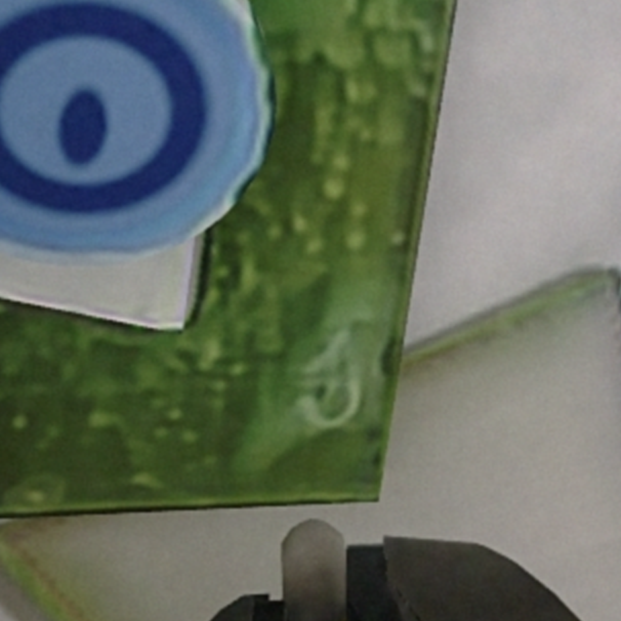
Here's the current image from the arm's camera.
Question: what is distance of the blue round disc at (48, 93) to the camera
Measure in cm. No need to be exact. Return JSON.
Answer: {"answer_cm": 10}

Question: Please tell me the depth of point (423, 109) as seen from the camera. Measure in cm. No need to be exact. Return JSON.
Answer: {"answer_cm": 12}

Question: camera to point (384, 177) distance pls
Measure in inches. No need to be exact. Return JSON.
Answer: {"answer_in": 5}

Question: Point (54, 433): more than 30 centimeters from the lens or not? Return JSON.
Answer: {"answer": false}

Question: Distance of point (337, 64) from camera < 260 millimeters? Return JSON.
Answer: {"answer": true}

